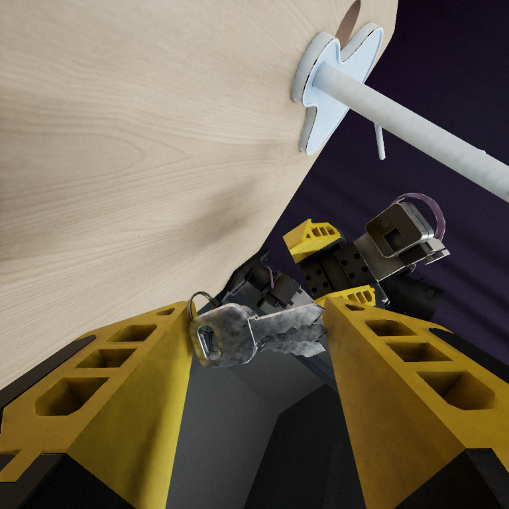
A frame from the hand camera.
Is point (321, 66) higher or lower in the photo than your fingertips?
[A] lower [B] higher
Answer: [B] higher
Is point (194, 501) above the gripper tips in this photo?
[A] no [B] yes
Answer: [A] no
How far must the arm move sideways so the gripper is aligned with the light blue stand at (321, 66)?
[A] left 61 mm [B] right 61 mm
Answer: [B] right 61 mm
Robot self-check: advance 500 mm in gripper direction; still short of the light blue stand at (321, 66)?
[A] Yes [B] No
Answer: [B] No
